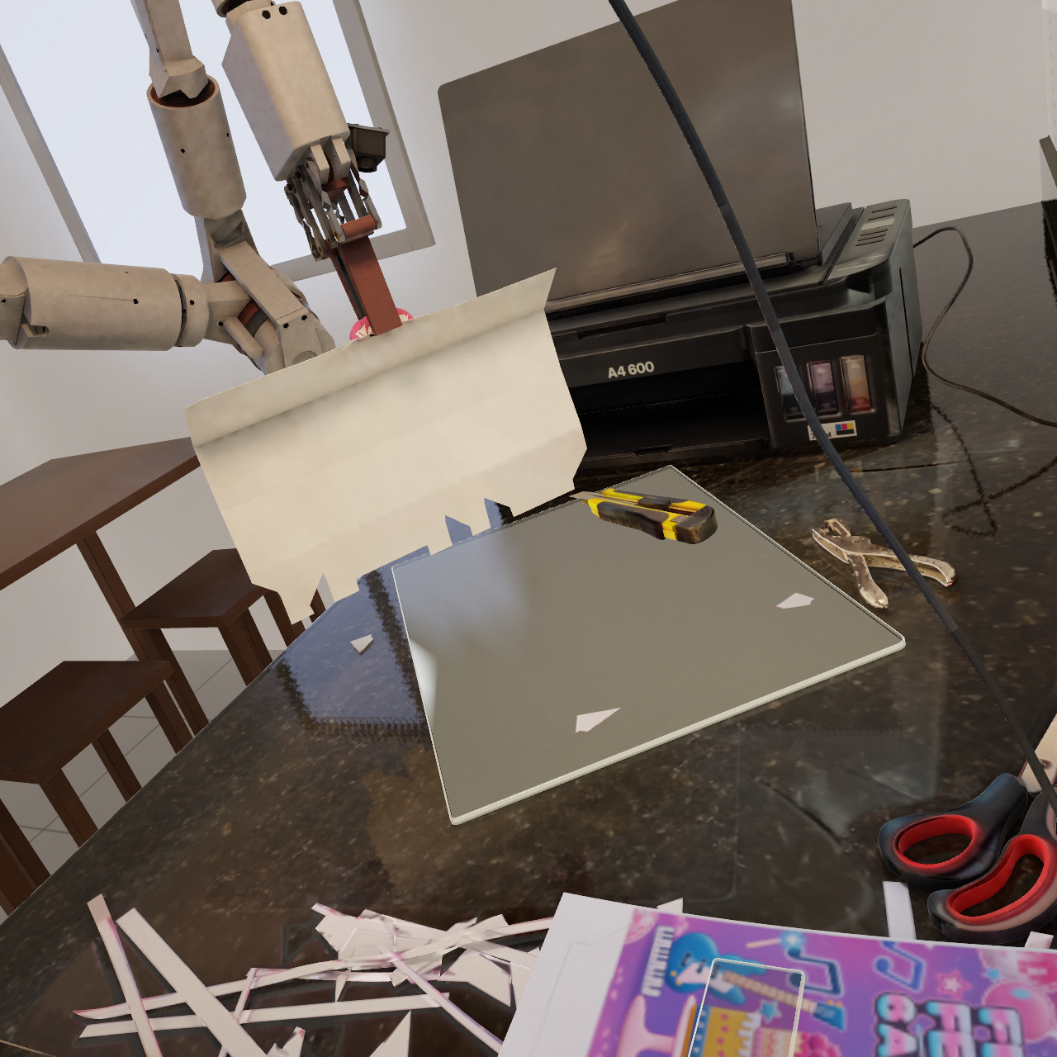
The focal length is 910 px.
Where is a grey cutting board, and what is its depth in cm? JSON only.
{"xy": [542, 646], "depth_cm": 68.9}
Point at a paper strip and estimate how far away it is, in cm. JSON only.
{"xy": [138, 1015], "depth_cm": 47.2}
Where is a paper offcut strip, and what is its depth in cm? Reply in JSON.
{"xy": [349, 962], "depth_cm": 46.1}
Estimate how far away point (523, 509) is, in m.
0.755
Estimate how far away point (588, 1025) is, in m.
0.344
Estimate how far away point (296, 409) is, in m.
0.657
